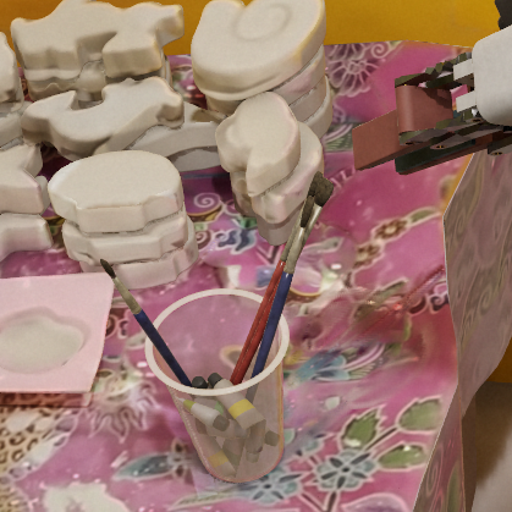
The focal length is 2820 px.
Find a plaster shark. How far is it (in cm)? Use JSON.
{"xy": [116, 36], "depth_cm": 160.8}
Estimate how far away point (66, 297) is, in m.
1.542
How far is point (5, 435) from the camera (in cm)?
149.8
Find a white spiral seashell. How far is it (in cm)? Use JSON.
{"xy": [292, 32], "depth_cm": 160.0}
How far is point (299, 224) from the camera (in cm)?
141.4
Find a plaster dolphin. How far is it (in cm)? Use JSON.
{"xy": [106, 122], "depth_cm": 158.4}
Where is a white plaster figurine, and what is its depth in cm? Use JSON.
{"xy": [119, 197], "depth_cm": 153.9}
